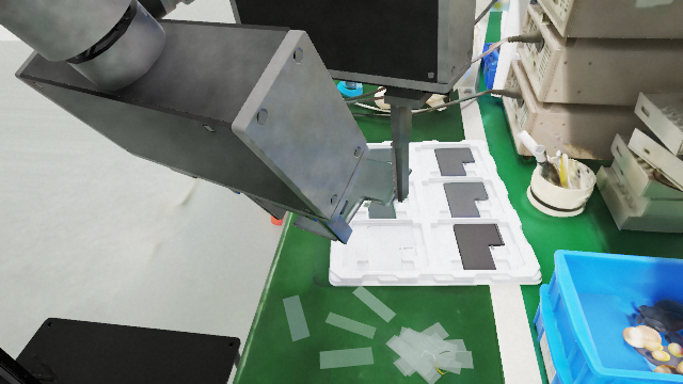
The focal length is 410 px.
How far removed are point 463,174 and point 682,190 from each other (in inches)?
11.52

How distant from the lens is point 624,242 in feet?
1.958

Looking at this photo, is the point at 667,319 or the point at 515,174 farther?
the point at 515,174

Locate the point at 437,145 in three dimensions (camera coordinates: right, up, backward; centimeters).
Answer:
(17.9, 8.7, -77.5)

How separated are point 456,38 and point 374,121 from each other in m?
0.643

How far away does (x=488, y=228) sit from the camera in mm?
613

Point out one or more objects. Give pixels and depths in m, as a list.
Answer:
- clear film strip (342, 322): 0.511 m
- white tray (381, 259): 0.583 m
- container (632, 160): 0.597 m
- blue bin (552, 329): 0.429 m

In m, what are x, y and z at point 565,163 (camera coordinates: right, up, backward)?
(0.331, 0.042, -0.610)

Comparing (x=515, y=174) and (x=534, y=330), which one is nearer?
(x=534, y=330)

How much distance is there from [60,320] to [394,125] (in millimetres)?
1086

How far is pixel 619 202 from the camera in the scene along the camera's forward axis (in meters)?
0.623

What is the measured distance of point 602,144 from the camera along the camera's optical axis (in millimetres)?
695

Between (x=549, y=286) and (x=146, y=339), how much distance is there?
0.886 m

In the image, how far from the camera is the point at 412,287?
550 millimetres

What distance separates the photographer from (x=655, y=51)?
58.7cm

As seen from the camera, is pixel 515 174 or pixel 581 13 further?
pixel 515 174

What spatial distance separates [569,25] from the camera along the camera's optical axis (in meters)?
0.576

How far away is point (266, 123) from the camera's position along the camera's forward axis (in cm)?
13.5
